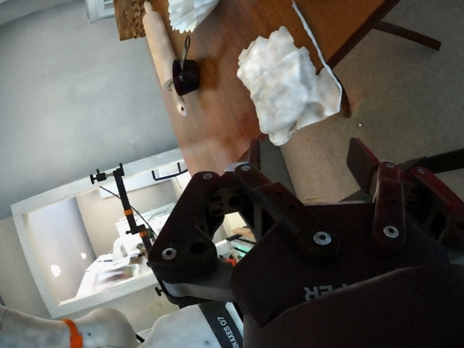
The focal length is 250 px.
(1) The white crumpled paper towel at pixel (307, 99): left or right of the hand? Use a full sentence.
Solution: Relative to the end effector, the white crumpled paper towel at pixel (307, 99) falls on the right.
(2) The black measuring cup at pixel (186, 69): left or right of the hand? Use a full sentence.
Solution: Relative to the end effector, the black measuring cup at pixel (186, 69) falls on the left.
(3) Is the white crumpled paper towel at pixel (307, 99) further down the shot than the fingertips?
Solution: No.
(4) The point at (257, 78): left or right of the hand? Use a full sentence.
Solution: Relative to the end effector, the point at (257, 78) falls on the left.
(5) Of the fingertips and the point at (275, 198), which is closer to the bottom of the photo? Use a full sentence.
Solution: The point at (275, 198) is closer to the bottom edge than the fingertips.
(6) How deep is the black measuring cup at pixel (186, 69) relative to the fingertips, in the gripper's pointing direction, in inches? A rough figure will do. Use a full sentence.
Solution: The gripper's remaining advance to be level with the black measuring cup at pixel (186, 69) is 13 in.
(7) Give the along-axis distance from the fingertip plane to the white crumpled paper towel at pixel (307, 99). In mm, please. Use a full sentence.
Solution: Looking down the gripper's axis, the fingertips are behind the white crumpled paper towel at pixel (307, 99) by 91 mm.
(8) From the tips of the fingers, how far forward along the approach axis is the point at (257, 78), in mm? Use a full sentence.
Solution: The fingertips would come level with the point at (257, 78) after a forward move of 130 mm.
